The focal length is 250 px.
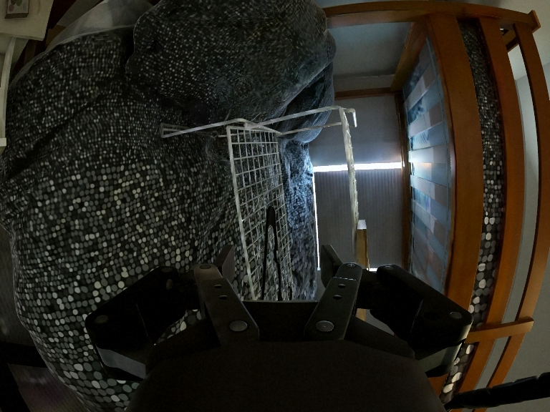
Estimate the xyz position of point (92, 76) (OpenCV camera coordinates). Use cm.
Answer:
(-29.9, -21.3, 29.9)

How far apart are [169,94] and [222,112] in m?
0.145

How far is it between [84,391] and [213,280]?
601 millimetres

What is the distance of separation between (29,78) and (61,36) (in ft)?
0.494

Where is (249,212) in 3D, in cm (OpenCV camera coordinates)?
(-7.9, 2.1, 78.5)

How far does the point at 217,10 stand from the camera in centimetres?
32.9

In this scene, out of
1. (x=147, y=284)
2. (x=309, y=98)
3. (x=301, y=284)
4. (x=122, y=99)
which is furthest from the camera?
(x=301, y=284)

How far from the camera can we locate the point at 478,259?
1.841ft

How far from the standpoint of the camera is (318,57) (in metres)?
0.663

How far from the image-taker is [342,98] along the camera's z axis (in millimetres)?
1534

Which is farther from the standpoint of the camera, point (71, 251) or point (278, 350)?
point (71, 251)

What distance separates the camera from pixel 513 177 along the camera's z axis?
19.14 inches

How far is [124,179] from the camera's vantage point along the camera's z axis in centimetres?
38.0

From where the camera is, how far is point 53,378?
1.901 ft

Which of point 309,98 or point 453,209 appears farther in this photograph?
point 309,98

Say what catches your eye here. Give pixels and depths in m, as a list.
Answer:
- white wire rack (232, 163): 0.416 m

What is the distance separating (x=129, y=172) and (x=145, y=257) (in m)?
0.157

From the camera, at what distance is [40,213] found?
288mm
